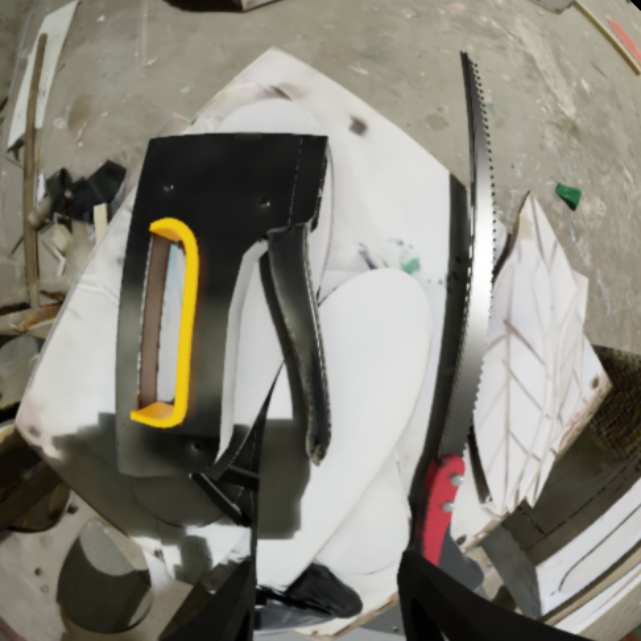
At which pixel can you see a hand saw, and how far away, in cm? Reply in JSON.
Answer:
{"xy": [431, 521], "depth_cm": 15.3}

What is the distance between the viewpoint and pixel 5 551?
0.644ft

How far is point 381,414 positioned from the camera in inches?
6.07

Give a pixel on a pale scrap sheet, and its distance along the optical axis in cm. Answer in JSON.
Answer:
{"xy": [46, 77], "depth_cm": 38.9}

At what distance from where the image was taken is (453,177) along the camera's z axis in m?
0.154

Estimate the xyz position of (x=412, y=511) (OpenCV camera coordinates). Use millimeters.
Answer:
(58, 116, 172)

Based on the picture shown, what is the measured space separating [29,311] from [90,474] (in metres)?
0.369

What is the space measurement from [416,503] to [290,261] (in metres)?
0.157

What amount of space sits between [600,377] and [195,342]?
0.257m

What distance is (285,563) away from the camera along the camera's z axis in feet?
0.507

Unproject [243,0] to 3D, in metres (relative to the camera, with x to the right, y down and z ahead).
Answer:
(-0.125, -0.586, 0.381)

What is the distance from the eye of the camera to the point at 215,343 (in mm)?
126

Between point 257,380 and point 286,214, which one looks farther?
point 257,380

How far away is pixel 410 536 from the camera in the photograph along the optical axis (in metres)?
0.174

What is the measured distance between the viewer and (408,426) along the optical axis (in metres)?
0.162

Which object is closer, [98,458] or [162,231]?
[162,231]

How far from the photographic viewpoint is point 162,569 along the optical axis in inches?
17.14

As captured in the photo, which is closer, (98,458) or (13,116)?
(98,458)

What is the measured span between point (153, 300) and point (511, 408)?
19.2 cm
